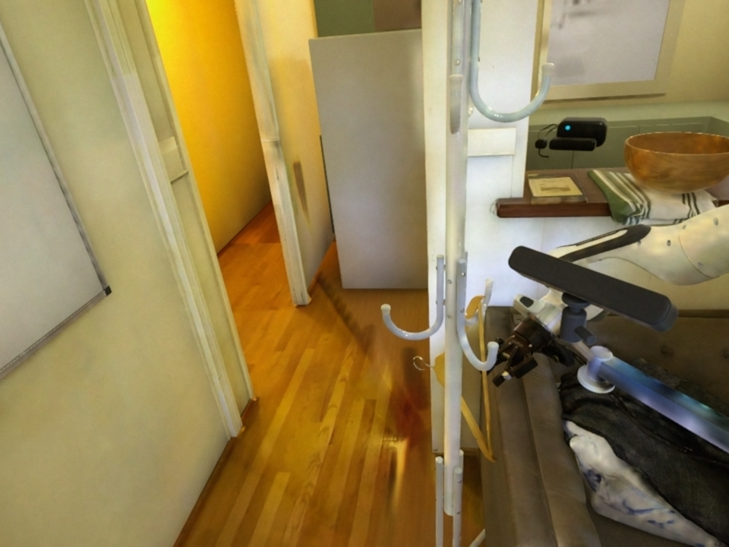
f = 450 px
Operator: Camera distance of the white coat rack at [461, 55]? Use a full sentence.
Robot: The camera sees the white coat rack at [461, 55] at a depth of 0.69 m.
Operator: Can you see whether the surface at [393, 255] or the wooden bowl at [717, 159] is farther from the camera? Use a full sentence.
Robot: When the surface at [393, 255] and the wooden bowl at [717, 159] are compared by camera distance, the farther is the surface at [393, 255].
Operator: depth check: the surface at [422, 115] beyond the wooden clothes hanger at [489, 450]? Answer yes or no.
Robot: Yes.
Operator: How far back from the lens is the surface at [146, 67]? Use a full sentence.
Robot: The surface at [146, 67] is at a depth of 1.48 m.
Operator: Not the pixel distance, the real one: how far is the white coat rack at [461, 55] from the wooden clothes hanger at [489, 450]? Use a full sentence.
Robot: Taking depth into account, the white coat rack at [461, 55] and the wooden clothes hanger at [489, 450] are 0.90 m apart.
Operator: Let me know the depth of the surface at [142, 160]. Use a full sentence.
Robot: The image puts the surface at [142, 160] at a depth of 1.44 m.
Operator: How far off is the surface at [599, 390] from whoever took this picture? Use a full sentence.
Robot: From the lens, the surface at [599, 390] is about 0.50 m away.
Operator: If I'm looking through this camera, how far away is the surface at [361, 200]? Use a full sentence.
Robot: In camera coordinates, the surface at [361, 200] has a depth of 2.72 m.
